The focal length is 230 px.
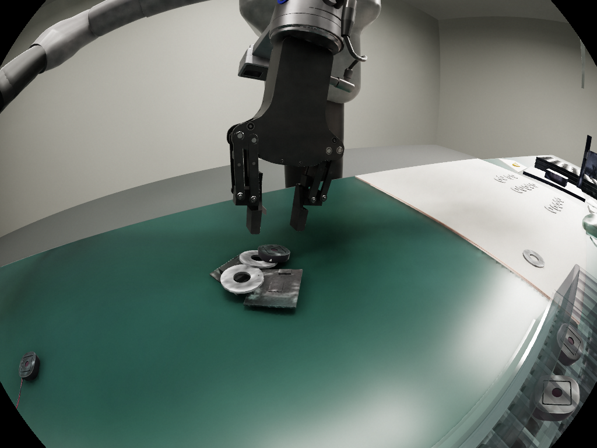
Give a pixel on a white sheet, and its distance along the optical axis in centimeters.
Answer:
(497,205), 28.8 centimeters

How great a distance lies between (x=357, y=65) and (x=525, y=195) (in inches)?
17.64

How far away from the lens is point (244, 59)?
22.1 cm

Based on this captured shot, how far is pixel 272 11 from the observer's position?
10.65 inches

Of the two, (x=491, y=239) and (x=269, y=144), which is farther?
(x=491, y=239)

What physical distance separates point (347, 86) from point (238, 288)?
0.593ft

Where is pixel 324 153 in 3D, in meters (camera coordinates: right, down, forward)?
(0.020, -0.054, 0.173)

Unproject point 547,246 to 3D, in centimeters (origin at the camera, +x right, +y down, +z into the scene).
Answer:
(33.2, 3.0, 18.1)

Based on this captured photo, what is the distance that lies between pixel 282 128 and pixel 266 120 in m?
0.01

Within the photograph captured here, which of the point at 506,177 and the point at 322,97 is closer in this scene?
the point at 322,97

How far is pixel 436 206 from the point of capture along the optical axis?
28.6 centimetres

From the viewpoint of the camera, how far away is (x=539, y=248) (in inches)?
7.11

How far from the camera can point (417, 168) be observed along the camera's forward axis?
45.2cm

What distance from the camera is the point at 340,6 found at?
11.0 cm

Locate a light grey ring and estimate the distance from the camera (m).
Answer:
[243,268], 0.182 m

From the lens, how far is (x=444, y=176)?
16.18 inches

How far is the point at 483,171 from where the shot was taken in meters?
0.47

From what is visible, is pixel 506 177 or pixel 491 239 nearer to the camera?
pixel 491 239

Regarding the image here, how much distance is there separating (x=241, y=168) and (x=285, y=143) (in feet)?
0.12
